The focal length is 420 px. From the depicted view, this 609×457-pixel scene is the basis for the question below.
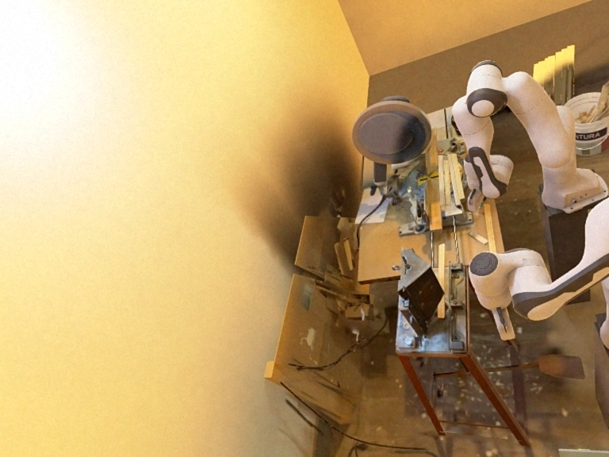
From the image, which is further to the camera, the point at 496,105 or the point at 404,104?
the point at 404,104

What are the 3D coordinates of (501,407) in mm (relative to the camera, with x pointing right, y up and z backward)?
(791, -717, -1686)

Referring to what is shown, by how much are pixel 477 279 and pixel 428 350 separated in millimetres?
504

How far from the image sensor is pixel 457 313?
4.906 feet

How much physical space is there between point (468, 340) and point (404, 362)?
26.1cm

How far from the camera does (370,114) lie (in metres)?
1.747

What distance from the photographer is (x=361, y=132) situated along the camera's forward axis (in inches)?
71.32

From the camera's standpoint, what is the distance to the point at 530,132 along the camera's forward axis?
4.756ft

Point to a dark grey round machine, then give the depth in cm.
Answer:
[398,130], 177.2 cm

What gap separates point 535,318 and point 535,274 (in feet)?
0.339

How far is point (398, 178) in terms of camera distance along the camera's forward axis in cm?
210.2

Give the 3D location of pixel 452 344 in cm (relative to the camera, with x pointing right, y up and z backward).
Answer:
(49.7, -39.0, -141.2)

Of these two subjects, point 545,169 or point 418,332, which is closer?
point 418,332

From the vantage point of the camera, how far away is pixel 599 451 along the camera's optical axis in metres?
1.412

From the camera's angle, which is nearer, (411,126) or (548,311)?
(548,311)

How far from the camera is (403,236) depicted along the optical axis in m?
1.984

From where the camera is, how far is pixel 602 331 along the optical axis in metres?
1.345

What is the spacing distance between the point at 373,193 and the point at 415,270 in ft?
3.209
